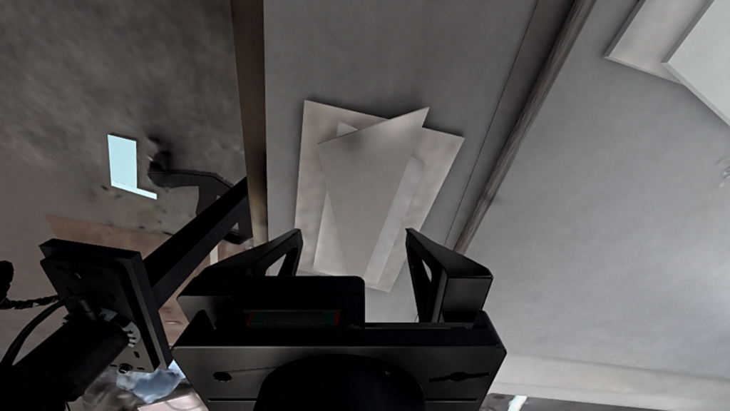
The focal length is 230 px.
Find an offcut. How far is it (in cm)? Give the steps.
Pixel: (349, 178)
Endpoints: (321, 165), (395, 194)
Apparent size = sqrt((395 - 321)^2 + (194 - 165)^2) = 79 px
True size: about 6.5 cm
Distance from the camera = focal length * true size / apparent size = 230 * 6.5 / 79 = 18.9 cm
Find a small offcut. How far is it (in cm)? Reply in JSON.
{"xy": [411, 168], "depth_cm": 18.9}
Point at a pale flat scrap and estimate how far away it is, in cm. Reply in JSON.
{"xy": [120, 168], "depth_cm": 116.8}
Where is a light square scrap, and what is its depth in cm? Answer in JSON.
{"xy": [641, 48], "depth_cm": 13.8}
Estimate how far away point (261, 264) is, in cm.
10.7
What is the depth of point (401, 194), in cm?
20.0
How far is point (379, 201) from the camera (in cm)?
19.8
